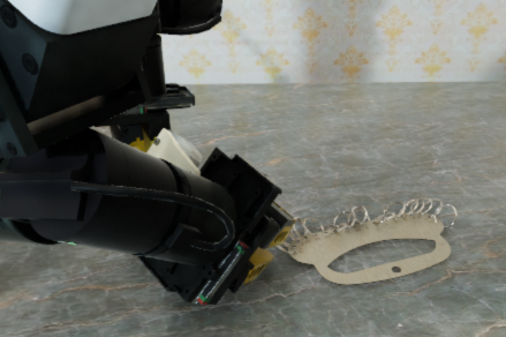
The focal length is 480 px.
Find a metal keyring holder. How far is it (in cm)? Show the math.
Position in the image: (319, 247)
Opposite edges: (289, 254), (440, 234)
Size in pixels = sqrt((440 - 289)^2 + (254 - 234)^2) = 152 px
Actual size: about 14.1 cm
Depth = focal length * actual size / size in pixels = 480 * 14.1 / 152 = 44.5 cm
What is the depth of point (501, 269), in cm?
39.9
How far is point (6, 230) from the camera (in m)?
0.255
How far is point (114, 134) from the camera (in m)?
0.482
